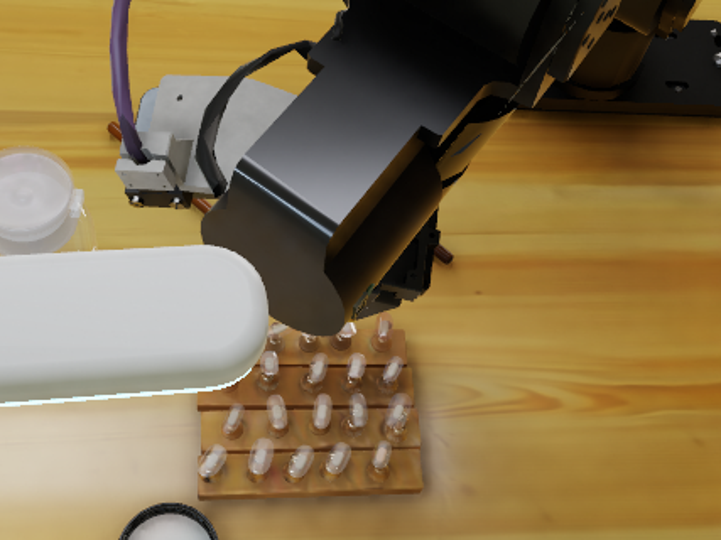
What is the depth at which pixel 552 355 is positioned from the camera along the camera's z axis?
2.121ft

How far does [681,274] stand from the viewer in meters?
0.68

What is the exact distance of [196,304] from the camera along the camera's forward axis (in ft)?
0.83

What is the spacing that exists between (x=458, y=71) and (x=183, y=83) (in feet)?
0.53

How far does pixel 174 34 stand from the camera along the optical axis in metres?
0.73

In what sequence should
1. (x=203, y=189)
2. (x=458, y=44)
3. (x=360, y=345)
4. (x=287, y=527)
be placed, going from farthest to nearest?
(x=360, y=345) > (x=287, y=527) > (x=203, y=189) > (x=458, y=44)

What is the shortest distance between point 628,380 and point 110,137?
0.33 metres

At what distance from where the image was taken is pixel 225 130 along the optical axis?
47.6 cm

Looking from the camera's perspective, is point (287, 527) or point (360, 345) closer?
point (287, 527)

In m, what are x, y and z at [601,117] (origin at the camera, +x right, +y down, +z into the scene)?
(0.151, -0.095, 0.734)

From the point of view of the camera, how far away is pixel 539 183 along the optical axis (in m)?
0.70

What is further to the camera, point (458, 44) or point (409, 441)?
point (409, 441)

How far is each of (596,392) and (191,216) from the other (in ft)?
0.80

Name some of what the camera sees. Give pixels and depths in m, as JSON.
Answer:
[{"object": "wooden nail tip strip", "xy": [374, 476], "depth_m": 0.586}, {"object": "nail tip stand", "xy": [319, 365], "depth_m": 0.589}, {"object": "white desk lamp", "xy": [218, 313], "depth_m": 0.254}]

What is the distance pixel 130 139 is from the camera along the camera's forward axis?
0.44 metres

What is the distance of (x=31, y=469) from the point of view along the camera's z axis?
580 millimetres

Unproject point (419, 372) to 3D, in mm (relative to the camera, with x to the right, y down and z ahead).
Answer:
(32, 55, 632)

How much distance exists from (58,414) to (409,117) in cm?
31.6
